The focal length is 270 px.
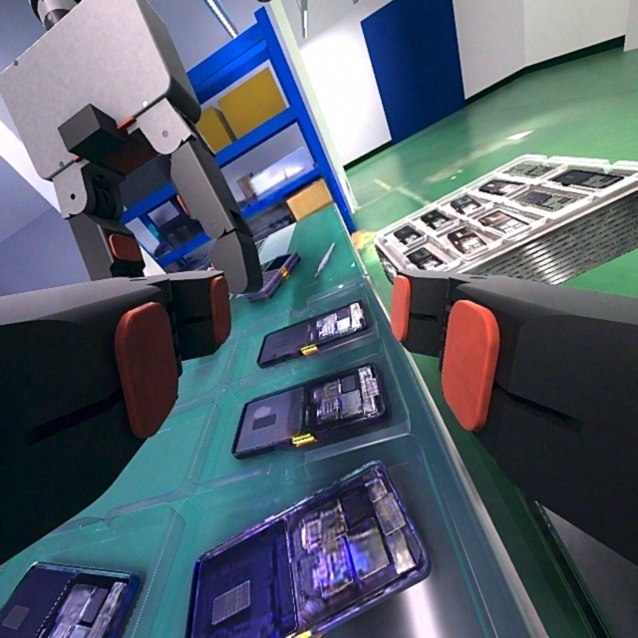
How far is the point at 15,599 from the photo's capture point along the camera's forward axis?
7.78 inches

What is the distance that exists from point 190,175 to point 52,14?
20.5 centimetres

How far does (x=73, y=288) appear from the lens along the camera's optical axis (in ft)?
0.268

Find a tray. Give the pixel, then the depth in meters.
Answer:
(600, 195), 0.536 meters

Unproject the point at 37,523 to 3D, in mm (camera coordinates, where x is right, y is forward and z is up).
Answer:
(-52, 50, -38)

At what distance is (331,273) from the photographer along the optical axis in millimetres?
404

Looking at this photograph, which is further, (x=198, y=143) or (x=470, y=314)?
(x=198, y=143)

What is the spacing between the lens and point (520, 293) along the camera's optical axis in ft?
0.231

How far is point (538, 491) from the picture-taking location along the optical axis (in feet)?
0.186

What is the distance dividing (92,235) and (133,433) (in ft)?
0.977

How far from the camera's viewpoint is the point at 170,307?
11.8cm

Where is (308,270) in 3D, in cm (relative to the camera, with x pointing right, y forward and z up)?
(-1.8, 45.4, 8.2)

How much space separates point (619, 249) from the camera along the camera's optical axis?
60.9 centimetres

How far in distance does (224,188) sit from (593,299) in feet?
0.933

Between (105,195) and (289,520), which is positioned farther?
(105,195)

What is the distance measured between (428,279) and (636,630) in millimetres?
516

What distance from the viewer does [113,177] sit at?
0.293 metres

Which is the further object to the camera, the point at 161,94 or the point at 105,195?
the point at 105,195
